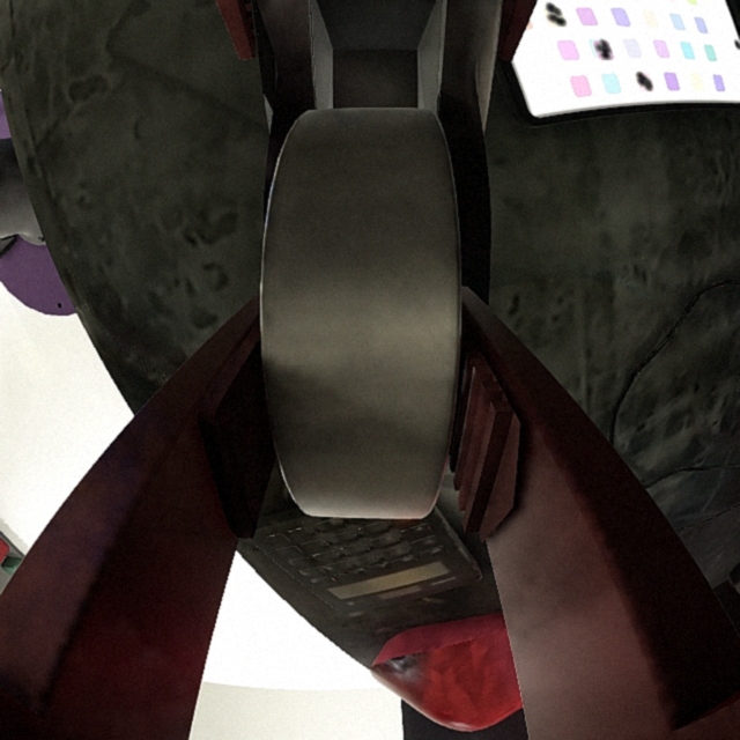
[request] How far does the cable at (620, 400) lie from the point of view of this shot? (Unit: cm)
[reply] Maybe 19.0 cm.
[request] How far does the tape roll at (342, 216) lie from the point of view of this shot? (Unit: cm)
[reply] Maybe 4.6 cm.
[request] How far does the spot at pixel (482, 165) lie from the point of view of this shot? (Unit: cm)
[reply] Maybe 8.1 cm.
